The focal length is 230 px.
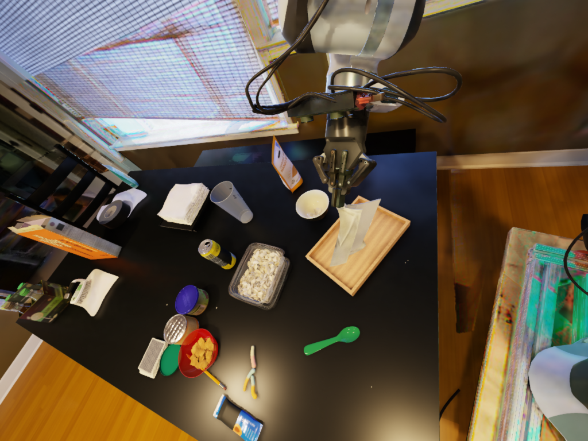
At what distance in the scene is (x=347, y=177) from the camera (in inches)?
17.41

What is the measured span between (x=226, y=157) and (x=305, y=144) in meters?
0.63

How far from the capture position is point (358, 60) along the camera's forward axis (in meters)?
0.35

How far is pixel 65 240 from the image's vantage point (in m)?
0.95

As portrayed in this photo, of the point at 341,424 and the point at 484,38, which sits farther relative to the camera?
the point at 484,38

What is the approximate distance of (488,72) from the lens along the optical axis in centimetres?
103.0

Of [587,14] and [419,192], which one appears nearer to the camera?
[419,192]

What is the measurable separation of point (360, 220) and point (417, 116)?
3.663 feet

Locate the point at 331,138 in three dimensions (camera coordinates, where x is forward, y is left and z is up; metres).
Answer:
(0.408, -0.068, 0.147)

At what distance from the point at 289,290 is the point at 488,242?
1.20 m

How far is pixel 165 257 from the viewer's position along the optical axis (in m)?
0.96

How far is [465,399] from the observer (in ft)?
3.16

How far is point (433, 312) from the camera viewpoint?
54.3 cm

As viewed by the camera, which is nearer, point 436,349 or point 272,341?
point 436,349

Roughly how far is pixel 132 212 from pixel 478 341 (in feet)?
6.04

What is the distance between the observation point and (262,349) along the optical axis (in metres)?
0.64

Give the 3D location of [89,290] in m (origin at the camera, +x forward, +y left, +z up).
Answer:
(1.026, 0.925, -0.316)
